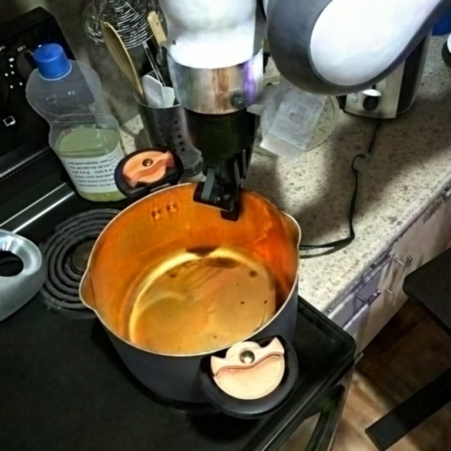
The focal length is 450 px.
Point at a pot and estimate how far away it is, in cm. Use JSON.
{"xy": [154, 283], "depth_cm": 61.4}
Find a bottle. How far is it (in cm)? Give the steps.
Pixel: (94, 165)
Edges: (49, 146), (115, 118)
Size in pixels = sqrt((115 - 49)^2 + (146 - 118)^2) = 72 px
Physical size: about 10.7 cm
Depth = focal length * physical size / size in pixels = 450 * 10.7 / 72 = 66.9 cm
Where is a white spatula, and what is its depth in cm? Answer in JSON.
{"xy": [151, 93], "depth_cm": 72.3}
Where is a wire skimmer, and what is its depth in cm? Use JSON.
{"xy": [91, 6], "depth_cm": 76.8}
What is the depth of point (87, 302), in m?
0.454
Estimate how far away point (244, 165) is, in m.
0.522
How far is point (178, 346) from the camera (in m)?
0.549
